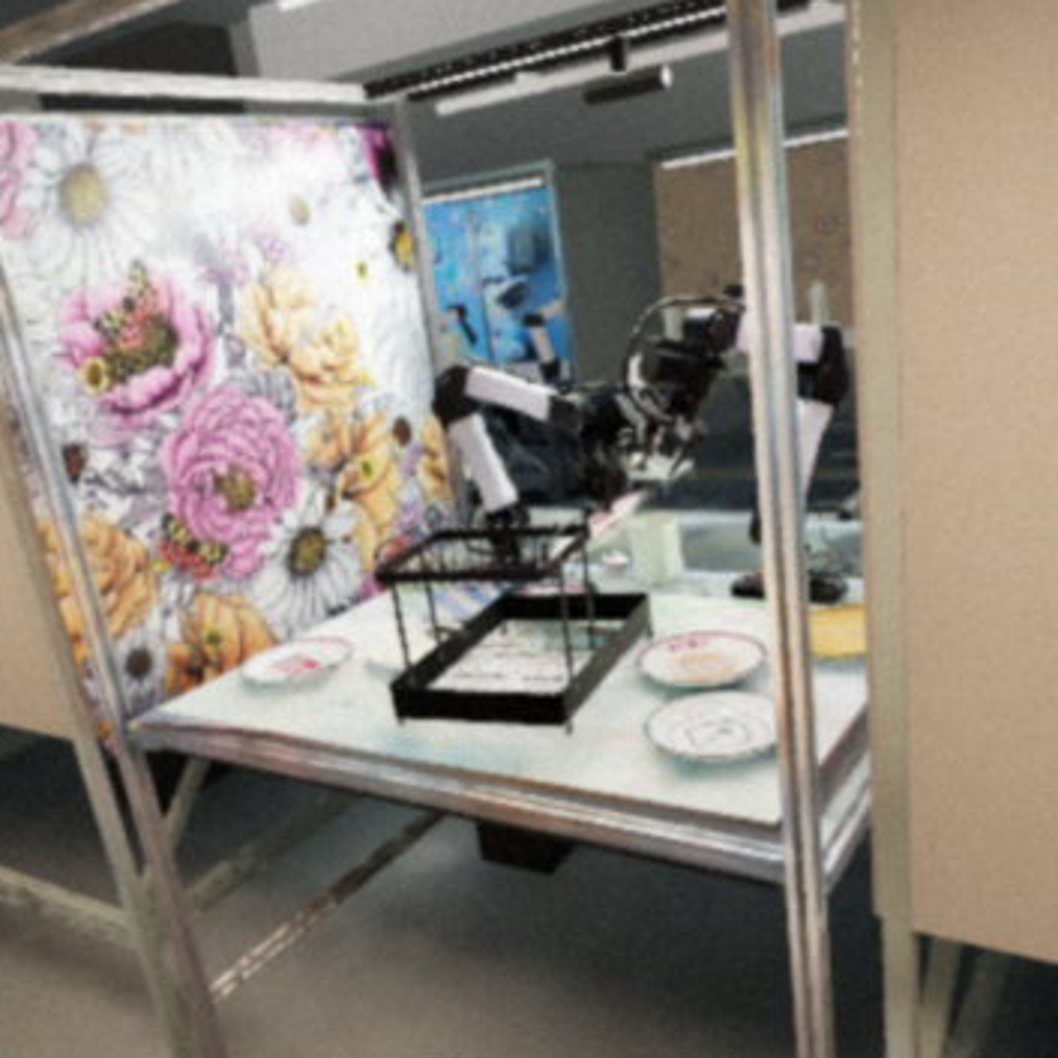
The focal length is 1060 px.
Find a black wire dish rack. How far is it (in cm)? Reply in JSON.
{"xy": [412, 705], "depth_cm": 155.6}
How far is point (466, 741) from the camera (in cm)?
151.7
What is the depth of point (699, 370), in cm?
168.0
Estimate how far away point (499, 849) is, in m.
2.627
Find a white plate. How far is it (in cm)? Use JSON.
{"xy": [295, 669], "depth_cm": 187.0}
